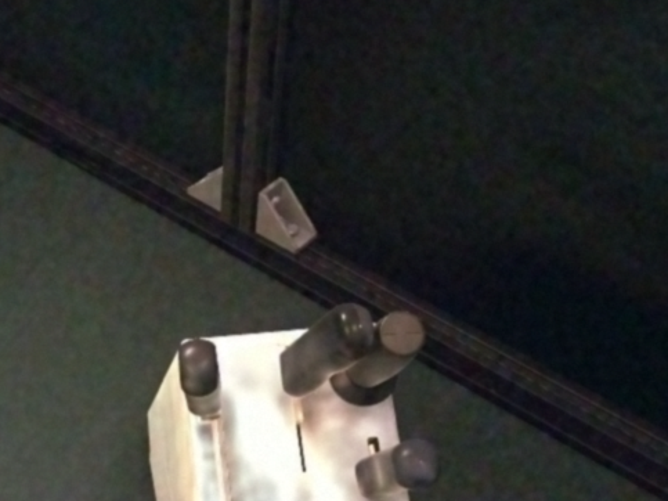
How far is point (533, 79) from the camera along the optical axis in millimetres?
525

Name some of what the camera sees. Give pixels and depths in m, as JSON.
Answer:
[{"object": "kitchen knife", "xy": [350, 339], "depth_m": 0.368}, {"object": "black handled knife", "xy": [206, 384], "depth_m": 0.348}]

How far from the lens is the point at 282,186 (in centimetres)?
63.9

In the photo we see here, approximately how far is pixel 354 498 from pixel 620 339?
0.647 feet

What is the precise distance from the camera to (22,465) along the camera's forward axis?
54.0cm

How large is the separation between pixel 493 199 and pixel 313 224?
0.388ft

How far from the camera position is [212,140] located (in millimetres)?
662

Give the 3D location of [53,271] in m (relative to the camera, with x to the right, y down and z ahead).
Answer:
(-0.144, 0.011, 0.636)

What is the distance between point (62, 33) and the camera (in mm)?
692

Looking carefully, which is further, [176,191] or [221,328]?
[176,191]

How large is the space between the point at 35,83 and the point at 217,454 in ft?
1.31

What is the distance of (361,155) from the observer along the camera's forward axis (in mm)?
603

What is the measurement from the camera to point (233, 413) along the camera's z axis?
0.41 meters

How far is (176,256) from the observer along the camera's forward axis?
655 millimetres

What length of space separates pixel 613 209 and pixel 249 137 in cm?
17.6

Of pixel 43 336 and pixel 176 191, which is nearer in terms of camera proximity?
pixel 43 336

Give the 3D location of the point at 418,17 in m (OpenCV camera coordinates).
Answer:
(0.036, -0.099, 0.543)
